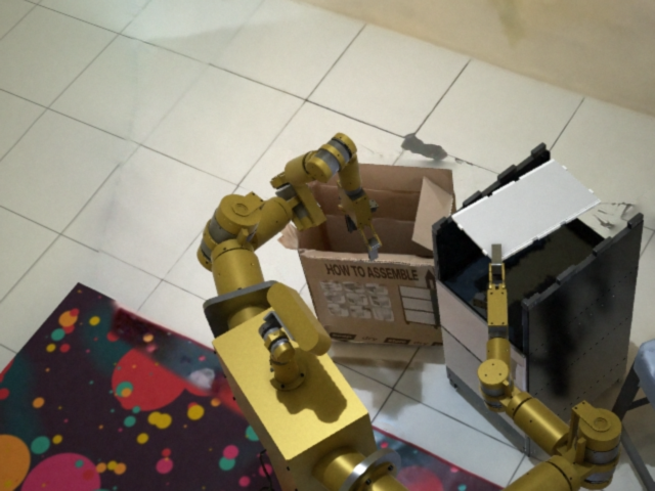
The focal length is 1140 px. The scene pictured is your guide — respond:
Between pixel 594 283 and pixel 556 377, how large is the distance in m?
0.312

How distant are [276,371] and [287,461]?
0.166m

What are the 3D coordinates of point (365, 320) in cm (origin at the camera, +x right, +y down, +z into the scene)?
(10.9, 21.3, 323.8)

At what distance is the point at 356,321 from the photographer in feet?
10.665

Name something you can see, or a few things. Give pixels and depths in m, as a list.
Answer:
- white panel (519, 226): 2.568 m

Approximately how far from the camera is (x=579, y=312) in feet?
8.827

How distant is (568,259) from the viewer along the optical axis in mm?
2800

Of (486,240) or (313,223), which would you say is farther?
(313,223)

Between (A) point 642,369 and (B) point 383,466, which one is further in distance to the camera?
(A) point 642,369

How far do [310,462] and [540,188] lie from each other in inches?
36.67

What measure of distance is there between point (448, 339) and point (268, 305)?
32.30 inches

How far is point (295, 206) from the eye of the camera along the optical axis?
2733 millimetres

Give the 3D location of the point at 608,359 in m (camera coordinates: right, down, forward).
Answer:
(0.737, 0.299, 2.998)

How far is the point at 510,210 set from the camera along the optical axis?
2.603 metres

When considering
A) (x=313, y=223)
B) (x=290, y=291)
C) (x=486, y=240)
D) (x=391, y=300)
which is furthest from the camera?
(x=391, y=300)

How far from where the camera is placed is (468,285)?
279.6cm

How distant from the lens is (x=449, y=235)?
8.949ft

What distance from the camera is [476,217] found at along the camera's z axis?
2.604 m
